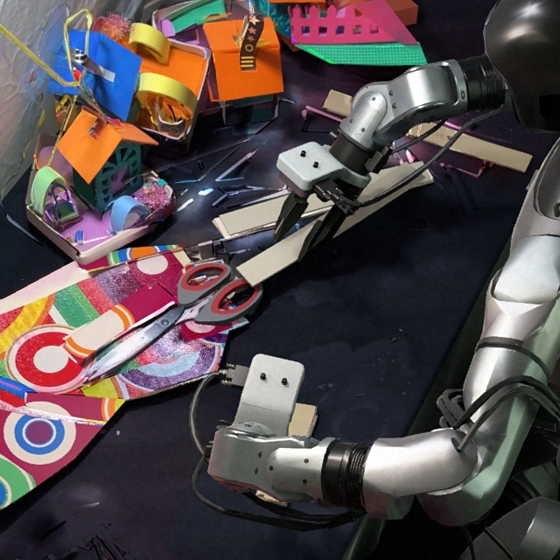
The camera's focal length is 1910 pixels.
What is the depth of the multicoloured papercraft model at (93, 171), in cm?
214.0
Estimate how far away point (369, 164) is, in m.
2.011
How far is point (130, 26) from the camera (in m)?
2.239
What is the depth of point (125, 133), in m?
2.092
